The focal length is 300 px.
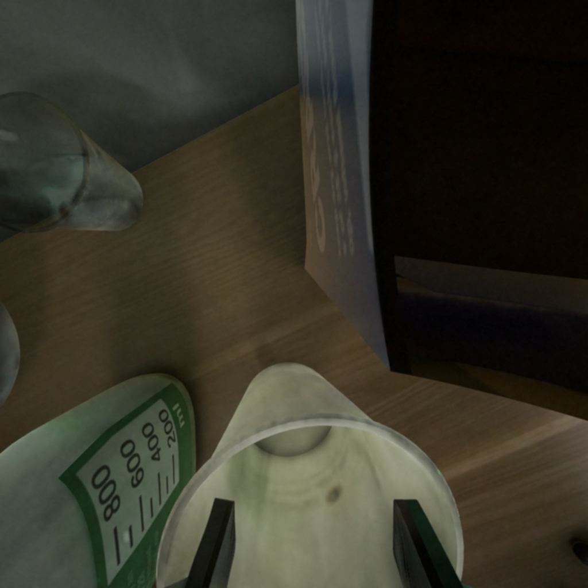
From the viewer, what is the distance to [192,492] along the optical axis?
80mm

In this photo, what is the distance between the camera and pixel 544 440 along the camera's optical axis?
23.1cm

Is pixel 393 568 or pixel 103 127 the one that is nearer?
pixel 393 568

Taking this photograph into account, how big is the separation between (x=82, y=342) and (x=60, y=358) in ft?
0.073

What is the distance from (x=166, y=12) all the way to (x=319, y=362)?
23.6 centimetres

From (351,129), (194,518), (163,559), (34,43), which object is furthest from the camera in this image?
(34,43)

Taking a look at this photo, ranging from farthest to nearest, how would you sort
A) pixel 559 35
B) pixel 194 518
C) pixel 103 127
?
pixel 103 127 → pixel 559 35 → pixel 194 518

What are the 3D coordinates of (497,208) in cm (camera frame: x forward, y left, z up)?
(21.4, -14.6, 6.2)

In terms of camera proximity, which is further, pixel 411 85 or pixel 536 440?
pixel 536 440

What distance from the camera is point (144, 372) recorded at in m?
0.234

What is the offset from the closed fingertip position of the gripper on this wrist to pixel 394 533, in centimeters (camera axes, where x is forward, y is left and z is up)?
(-0.5, -2.6, -0.2)

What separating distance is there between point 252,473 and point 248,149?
0.693 feet

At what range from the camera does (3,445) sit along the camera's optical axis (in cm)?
24.2

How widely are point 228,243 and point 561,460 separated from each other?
307mm

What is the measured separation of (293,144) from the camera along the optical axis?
21.6cm

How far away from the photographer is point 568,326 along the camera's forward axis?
3.3 centimetres

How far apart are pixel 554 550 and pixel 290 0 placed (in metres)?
0.452

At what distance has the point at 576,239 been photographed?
214 millimetres

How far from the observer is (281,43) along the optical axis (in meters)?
0.226

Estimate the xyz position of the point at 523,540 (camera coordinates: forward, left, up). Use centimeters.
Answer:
(23.9, -18.5, -19.7)

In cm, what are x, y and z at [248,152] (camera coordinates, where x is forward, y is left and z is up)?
(21.7, 3.3, 10.3)

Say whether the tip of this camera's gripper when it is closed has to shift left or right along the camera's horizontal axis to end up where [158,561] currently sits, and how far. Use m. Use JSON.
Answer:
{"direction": "left", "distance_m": 0.044}

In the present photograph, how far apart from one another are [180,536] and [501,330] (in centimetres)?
10.7

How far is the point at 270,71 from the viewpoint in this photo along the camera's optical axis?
9.83 inches

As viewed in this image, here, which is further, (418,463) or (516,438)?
(516,438)

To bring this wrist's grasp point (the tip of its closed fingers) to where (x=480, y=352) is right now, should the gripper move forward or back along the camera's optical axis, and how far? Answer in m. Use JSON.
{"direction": "back", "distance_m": 0.085}

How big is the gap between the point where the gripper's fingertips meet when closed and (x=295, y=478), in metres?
0.076
